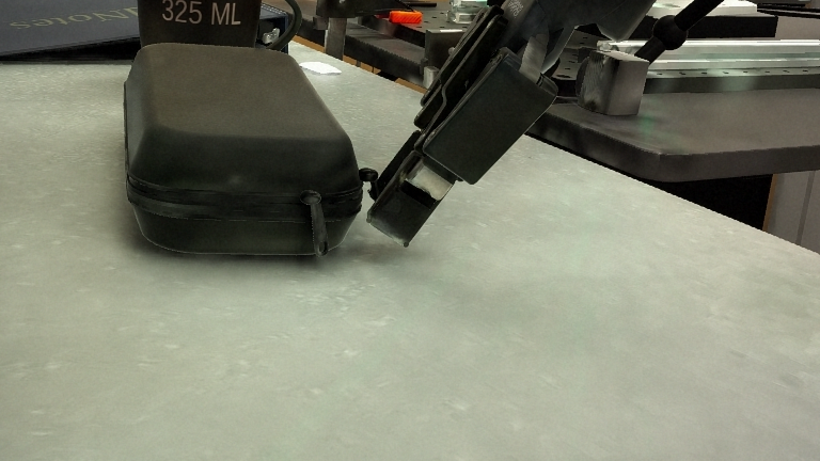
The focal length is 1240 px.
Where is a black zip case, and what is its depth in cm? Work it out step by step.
Position in the image: (200, 162)
Edge pixels: (125, 147), (354, 151)
Size in the image = √((354 − 125)² + (151 − 147)²) = 229 px
True size ≈ 10.7 cm
Depth = focal length × true size / size in the image = 1240 × 10.7 / 229 = 57.9 cm
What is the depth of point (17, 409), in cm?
40.0
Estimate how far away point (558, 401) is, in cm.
44.4
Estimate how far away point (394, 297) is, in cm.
52.8
